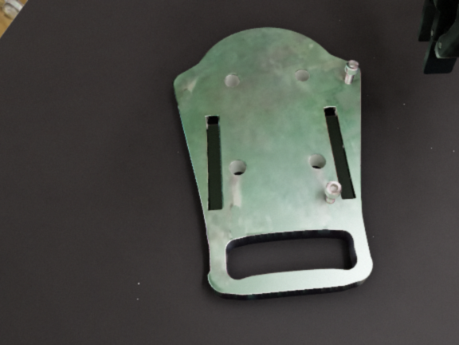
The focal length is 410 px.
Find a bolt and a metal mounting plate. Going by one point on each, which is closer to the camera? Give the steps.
Bolt: pixel (334, 192), depth ≈ 32.7 cm
Metal mounting plate: pixel (299, 124), depth ≈ 38.7 cm
Comparison: 32.7 < 38.7
Answer: bolt
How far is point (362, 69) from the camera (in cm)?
44.7
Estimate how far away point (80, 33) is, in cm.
47.4
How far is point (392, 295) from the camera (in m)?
0.332
